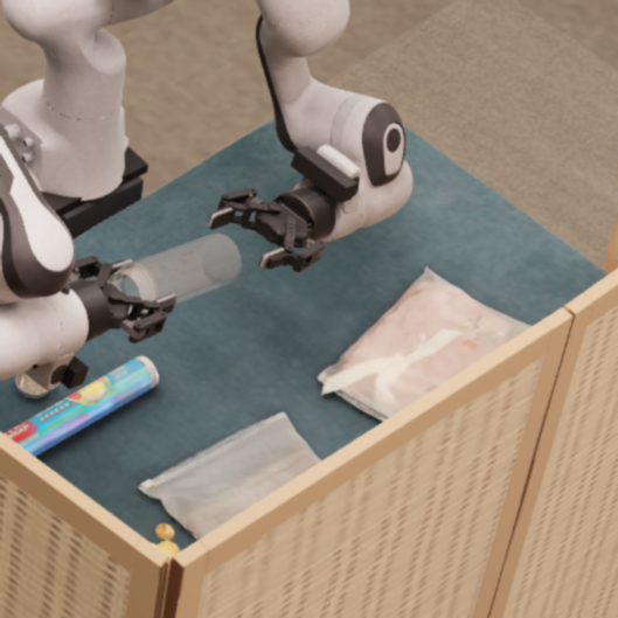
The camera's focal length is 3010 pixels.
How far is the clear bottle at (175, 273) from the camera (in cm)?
382.0
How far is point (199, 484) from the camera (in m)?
3.921
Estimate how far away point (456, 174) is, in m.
4.407
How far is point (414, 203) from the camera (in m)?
4.353
